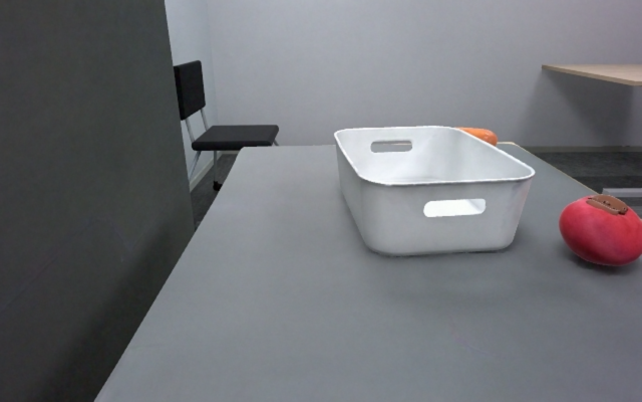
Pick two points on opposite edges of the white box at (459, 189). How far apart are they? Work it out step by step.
Physical size ≈ 23.3 cm
Edge pixels: (343, 193), (529, 187)
Apparent size = √((529 − 343)² + (193 − 187)²) = 186 px
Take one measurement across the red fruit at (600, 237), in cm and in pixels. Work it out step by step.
Physical size ≈ 7.8 cm
Edge pixels: (600, 194), (600, 264)
Apparent size = 264 − 194 = 70 px
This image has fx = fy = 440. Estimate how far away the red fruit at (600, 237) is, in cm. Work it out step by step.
Depth = focal length × physical size ÷ apparent size = 440 × 7.8 ÷ 70 = 49.0 cm
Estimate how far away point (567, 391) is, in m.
0.318
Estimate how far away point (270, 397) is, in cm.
31.6
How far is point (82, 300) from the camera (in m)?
0.617
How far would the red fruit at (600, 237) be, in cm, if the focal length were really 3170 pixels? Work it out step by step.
Depth = focal length × physical size ÷ apparent size = 3170 × 7.8 ÷ 70 = 353.2 cm
